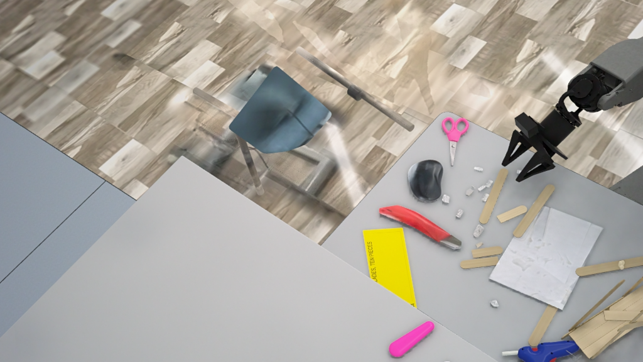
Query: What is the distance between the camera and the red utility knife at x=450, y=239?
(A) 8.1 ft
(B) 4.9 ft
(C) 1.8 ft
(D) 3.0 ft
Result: (B)
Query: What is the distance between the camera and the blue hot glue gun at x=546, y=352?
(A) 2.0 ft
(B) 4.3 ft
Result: (B)
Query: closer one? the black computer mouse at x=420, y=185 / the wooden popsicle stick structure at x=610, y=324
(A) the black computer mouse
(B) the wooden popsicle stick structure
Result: (B)
